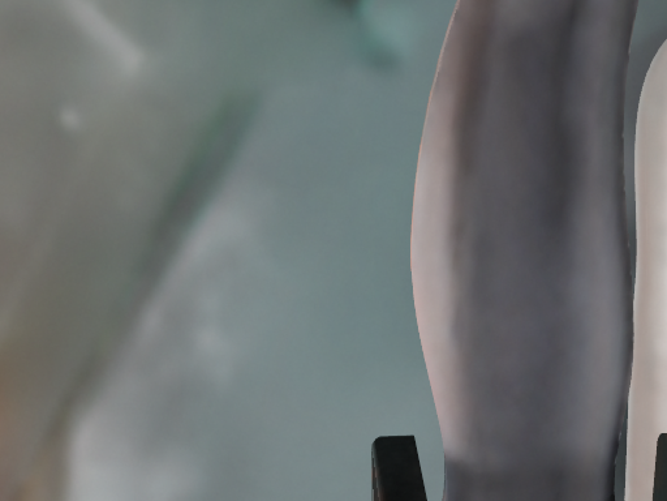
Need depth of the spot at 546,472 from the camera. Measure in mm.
146 mm.
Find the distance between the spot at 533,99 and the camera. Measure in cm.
13.5 cm.
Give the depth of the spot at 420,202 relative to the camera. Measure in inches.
5.6 in.
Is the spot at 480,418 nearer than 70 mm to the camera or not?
Nope.
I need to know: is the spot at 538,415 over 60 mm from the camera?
Yep.
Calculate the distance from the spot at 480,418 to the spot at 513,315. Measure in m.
0.017 m.
